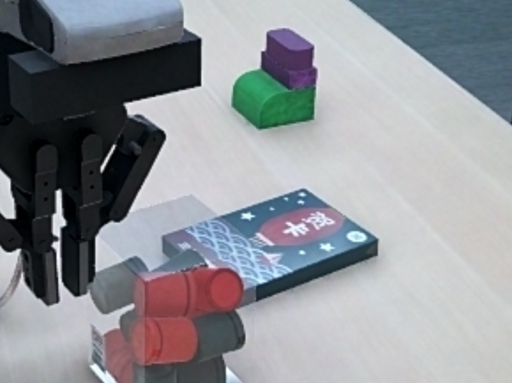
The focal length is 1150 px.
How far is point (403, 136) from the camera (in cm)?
113.4
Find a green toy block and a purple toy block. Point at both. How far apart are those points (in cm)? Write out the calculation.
Green toy block: pixel (253, 85), depth ≈ 116.0 cm
Purple toy block: pixel (293, 69), depth ≈ 113.3 cm
Gap across the image ≈ 4.1 cm
Depth gap = 116.0 - 113.3 = 2.7 cm
Straight-line distance = sqrt(gap across the image^2 + depth gap^2) = sqrt(4.1^2 + 2.7^2) = 4.9 cm
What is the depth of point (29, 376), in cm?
79.1
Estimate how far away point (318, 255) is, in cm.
90.3
